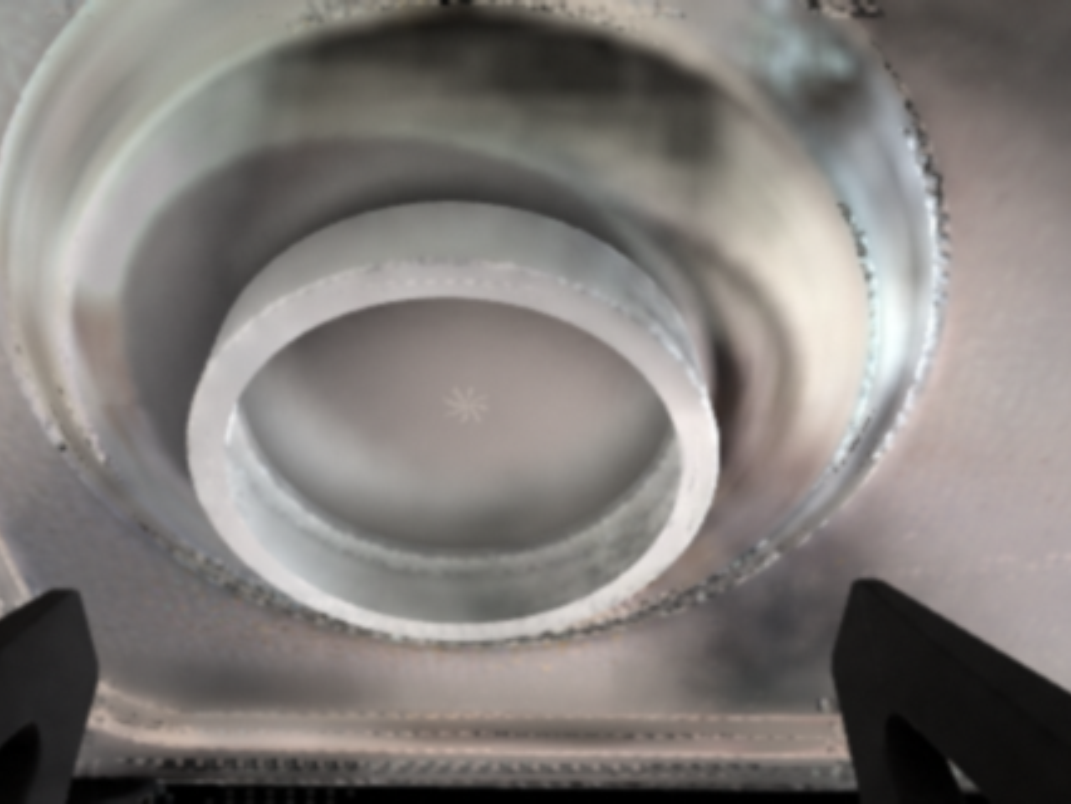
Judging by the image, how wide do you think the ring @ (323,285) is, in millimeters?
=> Approx. 68 millimeters
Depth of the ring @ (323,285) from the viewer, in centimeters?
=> Approx. 10.9 centimeters
